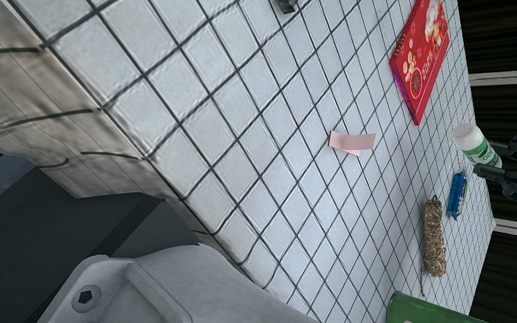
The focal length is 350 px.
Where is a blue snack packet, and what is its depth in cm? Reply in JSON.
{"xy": [456, 198], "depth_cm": 77.2}
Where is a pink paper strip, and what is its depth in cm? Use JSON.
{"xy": [342, 144], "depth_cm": 43.2}
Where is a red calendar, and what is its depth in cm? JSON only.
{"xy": [419, 54], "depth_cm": 57.0}
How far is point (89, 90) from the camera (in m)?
0.22
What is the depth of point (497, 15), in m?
1.10
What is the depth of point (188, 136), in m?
0.28
